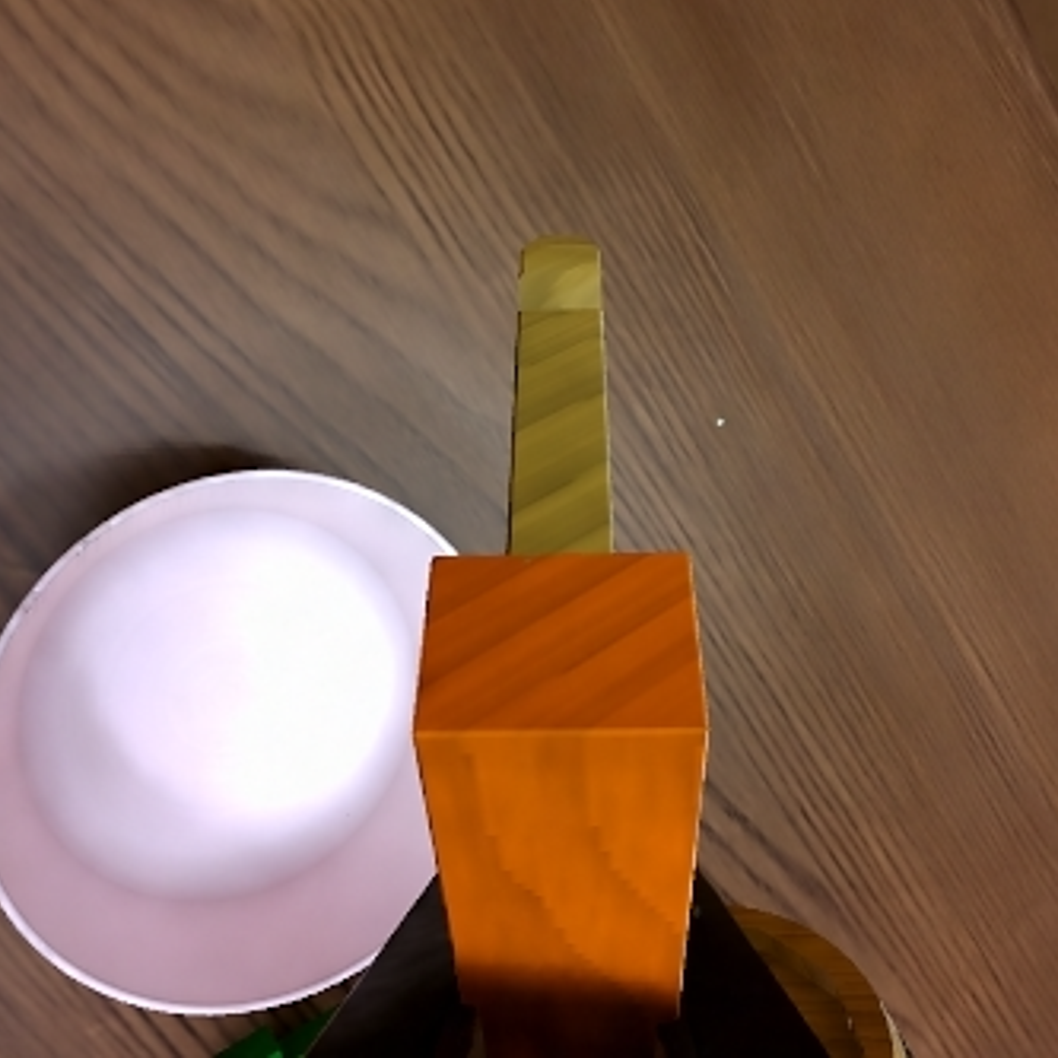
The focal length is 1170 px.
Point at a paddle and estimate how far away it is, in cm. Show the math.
Location: (554, 827)
Edges: (420, 646), (698, 646)
Size in the image = 698 - 420 = 278 px
Physical size ~ 1.2 cm
Depth = focal length * physical size / size in the image = 1170 * 1.2 / 278 = 5.1 cm
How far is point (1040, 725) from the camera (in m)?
0.441
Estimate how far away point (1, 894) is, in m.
0.234
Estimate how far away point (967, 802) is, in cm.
42.5
